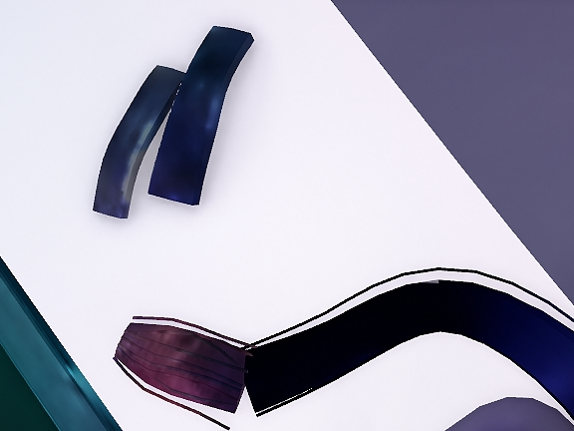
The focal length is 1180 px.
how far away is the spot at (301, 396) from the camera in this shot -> 82.6 cm
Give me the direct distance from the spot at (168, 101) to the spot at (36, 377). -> 22.7 cm
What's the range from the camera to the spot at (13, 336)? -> 87.4 cm
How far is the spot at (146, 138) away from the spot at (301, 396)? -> 22.2 cm
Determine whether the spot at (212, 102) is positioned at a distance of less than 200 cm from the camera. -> yes
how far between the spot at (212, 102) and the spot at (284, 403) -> 22.7 cm
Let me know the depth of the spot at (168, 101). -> 88.7 cm
